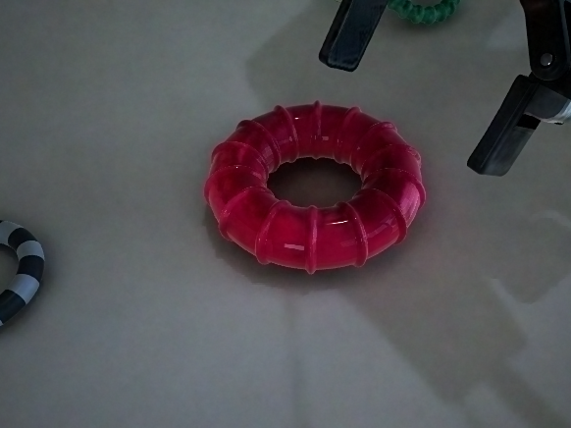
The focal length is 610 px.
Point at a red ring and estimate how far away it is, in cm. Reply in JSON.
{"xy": [348, 236], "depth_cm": 23.3}
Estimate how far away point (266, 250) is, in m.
0.238
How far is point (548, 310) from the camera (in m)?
0.236
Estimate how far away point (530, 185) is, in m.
0.283
